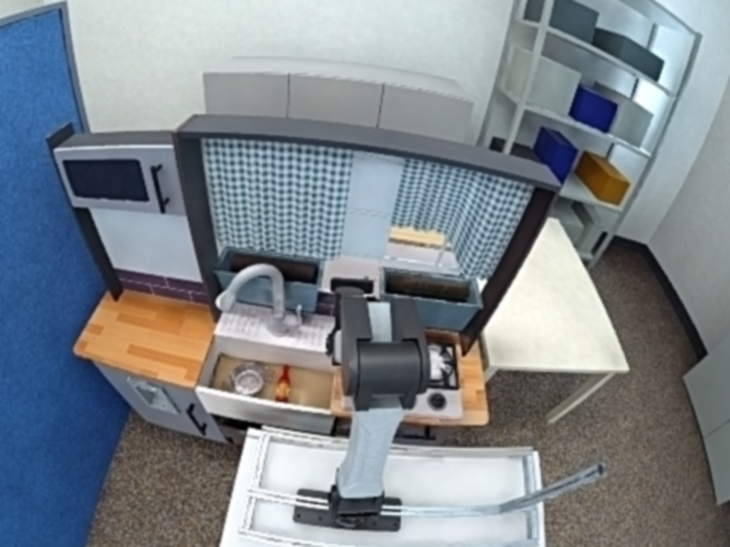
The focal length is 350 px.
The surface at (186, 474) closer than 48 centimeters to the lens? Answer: No.
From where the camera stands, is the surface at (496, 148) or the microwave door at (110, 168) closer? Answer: microwave door at (110, 168)
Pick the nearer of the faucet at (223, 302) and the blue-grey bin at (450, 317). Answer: faucet
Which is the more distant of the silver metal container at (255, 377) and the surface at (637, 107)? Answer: surface at (637, 107)
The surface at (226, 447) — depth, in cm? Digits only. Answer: 107.4
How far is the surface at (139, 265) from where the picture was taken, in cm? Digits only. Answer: 77.5
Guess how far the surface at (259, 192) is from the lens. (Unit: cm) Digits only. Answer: 64.6
